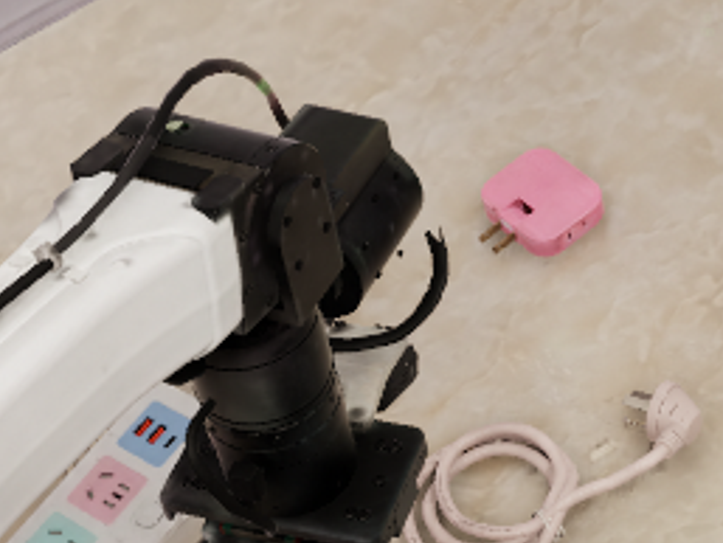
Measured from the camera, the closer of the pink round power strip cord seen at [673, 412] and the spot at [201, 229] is the spot at [201, 229].
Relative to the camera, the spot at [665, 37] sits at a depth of 1.171 metres.
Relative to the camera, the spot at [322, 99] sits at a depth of 1.200 metres.
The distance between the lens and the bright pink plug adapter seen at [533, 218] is 1.078 metres.
